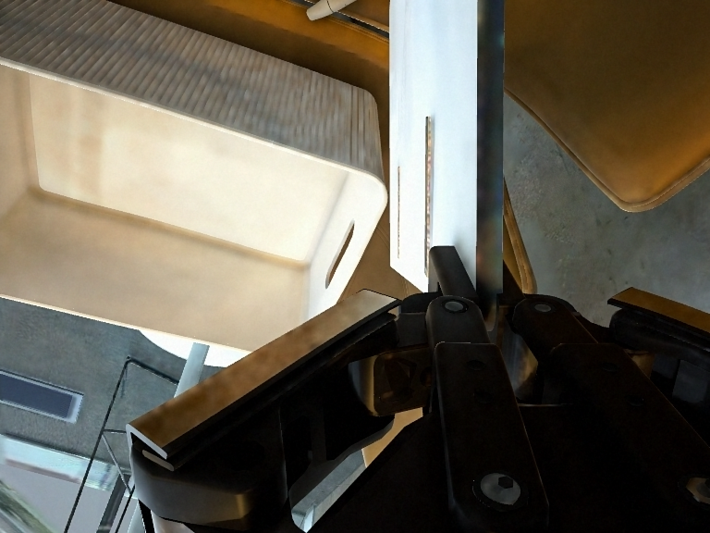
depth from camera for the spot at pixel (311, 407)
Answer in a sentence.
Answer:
It's about 10.1 centimetres away.
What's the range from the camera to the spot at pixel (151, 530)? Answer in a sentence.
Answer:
The depth is 8.9 centimetres.
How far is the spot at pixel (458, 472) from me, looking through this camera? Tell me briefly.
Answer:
Estimated at 7.2 centimetres.
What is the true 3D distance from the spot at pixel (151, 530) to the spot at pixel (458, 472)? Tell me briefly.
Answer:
Straight line: 5.1 centimetres.
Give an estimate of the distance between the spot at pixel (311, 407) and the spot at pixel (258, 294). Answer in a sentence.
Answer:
They're about 60.5 centimetres apart.
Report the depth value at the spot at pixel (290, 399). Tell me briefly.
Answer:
9.5 centimetres from the camera.
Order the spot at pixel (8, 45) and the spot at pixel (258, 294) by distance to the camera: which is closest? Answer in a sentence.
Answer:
The closer one is the spot at pixel (8, 45).
